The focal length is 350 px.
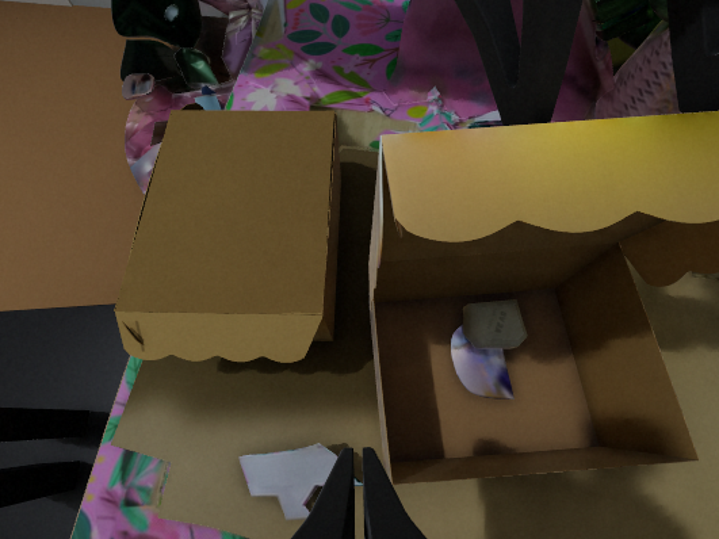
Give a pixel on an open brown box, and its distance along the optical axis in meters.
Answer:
(553, 199), 0.084 meters

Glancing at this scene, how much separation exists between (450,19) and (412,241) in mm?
265

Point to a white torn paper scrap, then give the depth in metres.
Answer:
[272,474], 0.202 metres

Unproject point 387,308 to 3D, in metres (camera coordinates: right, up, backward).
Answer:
(0.020, -0.030, -0.258)

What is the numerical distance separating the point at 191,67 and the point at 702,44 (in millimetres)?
1471

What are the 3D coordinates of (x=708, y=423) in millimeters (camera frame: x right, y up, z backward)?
(228, -102, -227)

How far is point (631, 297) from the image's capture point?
191 mm

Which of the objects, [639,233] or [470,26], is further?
[639,233]

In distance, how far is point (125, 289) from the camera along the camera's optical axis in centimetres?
18.8

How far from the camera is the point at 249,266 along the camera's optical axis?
194mm

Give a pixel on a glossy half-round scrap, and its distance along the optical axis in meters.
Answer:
[471, 369], 0.232 meters

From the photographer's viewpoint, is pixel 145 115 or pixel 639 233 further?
pixel 145 115

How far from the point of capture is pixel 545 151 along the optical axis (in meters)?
0.088

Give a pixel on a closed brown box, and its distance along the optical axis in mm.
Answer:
[230,256], 197 mm

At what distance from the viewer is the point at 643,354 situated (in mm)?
184

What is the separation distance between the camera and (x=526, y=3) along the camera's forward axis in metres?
0.085

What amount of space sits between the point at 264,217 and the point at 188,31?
4.614ft

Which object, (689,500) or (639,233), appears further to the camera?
(689,500)

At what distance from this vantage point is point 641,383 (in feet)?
0.611

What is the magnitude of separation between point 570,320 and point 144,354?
27.3 cm

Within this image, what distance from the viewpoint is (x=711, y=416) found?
229 mm
